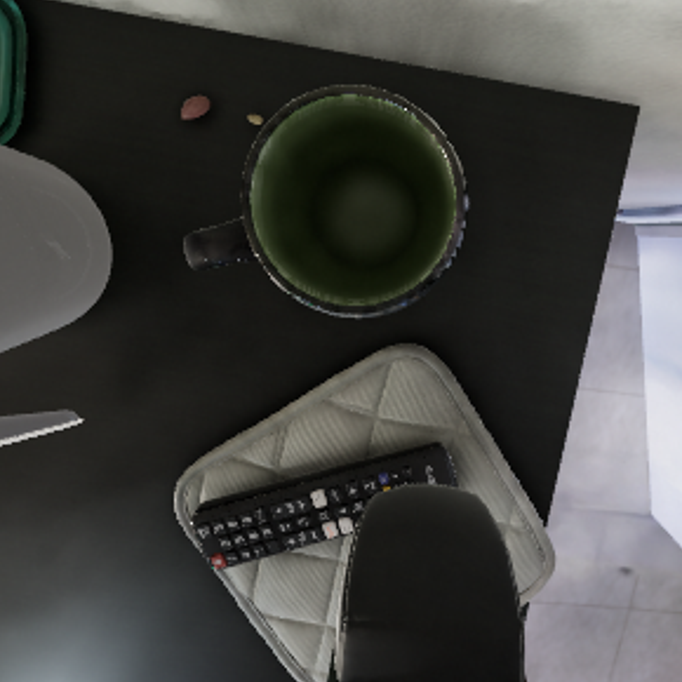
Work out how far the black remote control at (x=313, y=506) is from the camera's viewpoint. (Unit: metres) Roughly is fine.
About 0.29 metres.

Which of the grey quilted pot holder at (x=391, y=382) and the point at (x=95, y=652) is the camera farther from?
The point at (x=95, y=652) sits farther back.

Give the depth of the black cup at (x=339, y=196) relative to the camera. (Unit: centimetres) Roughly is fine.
Close to 27 centimetres.

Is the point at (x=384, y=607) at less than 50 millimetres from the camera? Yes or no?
no

